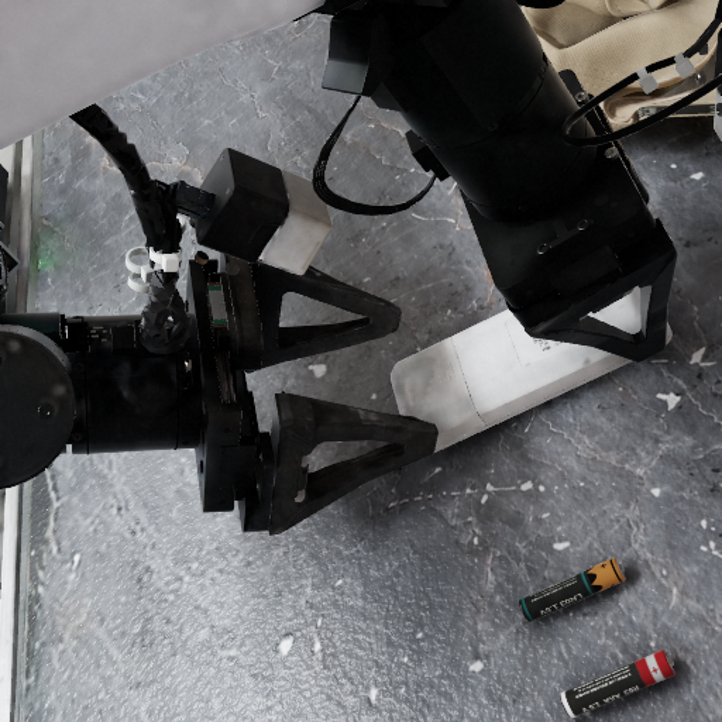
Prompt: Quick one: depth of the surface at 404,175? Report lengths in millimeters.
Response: about 737 mm

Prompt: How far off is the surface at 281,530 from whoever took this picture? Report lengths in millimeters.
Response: about 543 mm

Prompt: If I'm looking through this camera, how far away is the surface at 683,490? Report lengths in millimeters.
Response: about 519 mm

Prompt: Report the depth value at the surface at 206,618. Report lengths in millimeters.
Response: about 602 mm

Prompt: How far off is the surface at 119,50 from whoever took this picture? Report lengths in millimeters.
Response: about 352 mm

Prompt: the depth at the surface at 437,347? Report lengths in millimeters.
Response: about 607 mm

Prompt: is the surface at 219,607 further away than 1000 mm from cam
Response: nope

